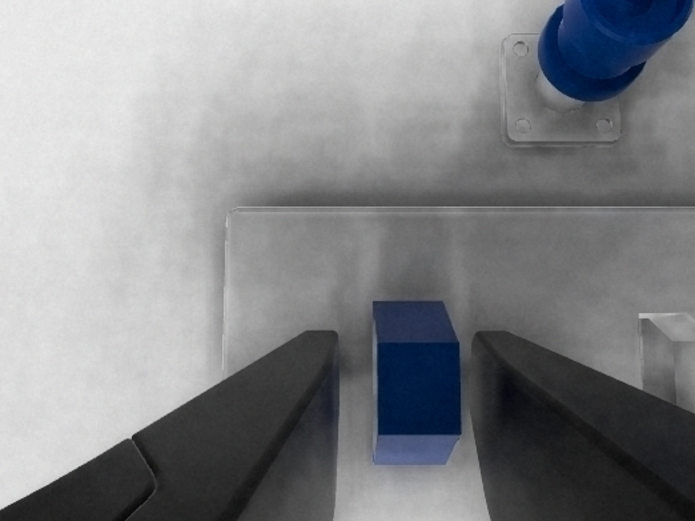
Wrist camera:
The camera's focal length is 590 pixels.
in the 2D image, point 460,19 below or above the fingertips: above
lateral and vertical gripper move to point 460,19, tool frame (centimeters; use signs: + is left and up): (-1.0, 4.4)
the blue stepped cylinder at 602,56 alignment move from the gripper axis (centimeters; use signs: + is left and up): (-2.3, 3.8)
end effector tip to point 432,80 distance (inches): 1.9
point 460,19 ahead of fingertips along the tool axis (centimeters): 3.5
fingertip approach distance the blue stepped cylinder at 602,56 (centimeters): 0.7
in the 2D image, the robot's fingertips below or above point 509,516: above
